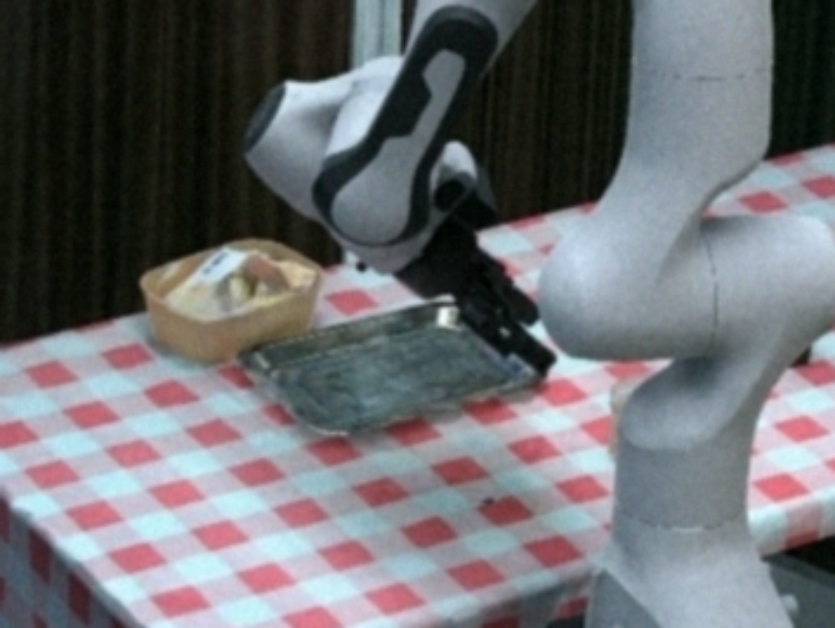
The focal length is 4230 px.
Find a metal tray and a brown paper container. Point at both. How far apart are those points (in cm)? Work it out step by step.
Metal tray: pixel (406, 355), depth ≈ 398.3 cm
Brown paper container: pixel (211, 348), depth ≈ 392.9 cm
Gap across the image ≈ 17.7 cm
Depth gap = 398.3 − 392.9 = 5.4 cm
Straight-line distance = √(gap across the image² + depth gap²) = √(17.7² + 5.4²) = 18.5 cm
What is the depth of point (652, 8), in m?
3.262
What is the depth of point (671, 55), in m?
3.261
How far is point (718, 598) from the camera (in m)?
3.443
